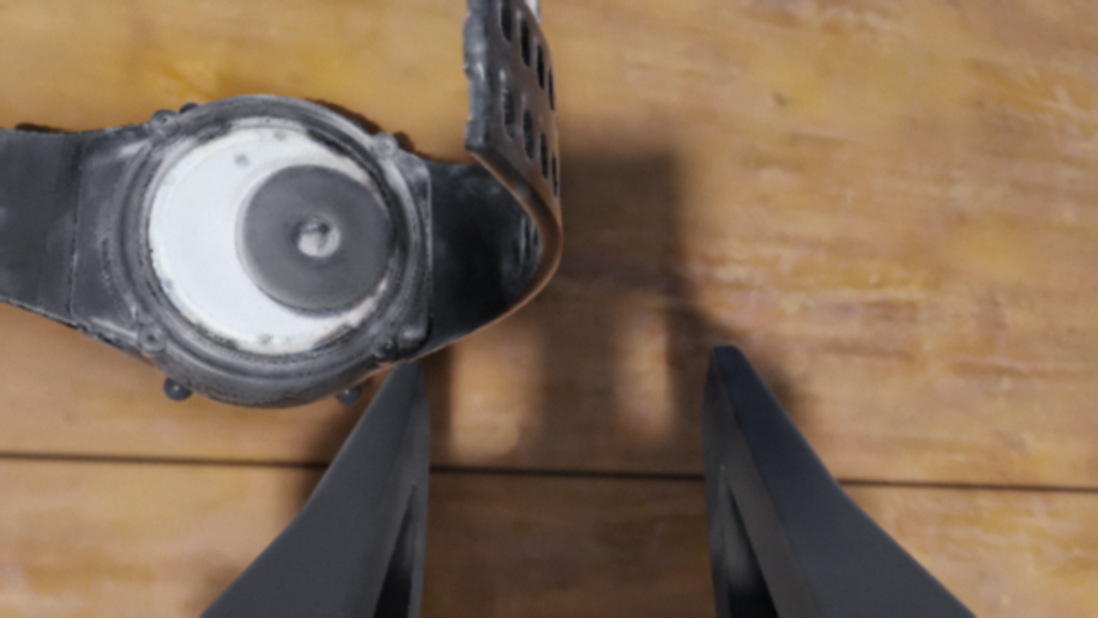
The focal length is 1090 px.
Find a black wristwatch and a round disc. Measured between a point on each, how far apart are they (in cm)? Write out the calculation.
Black wristwatch: at (91, 248), depth ~ 15.2 cm
Round disc: at (314, 254), depth ~ 16.1 cm
Gap in the image plane ~ 2.9 cm
Depth gap = 16.1 - 15.2 = 0.9 cm
Total distance = sqrt(gap in the image plane**2 + depth gap**2) = sqrt(2.9**2 + 0.9**2) = 3.0 cm
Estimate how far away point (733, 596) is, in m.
0.12
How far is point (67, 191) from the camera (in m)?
0.15
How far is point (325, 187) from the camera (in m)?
0.16
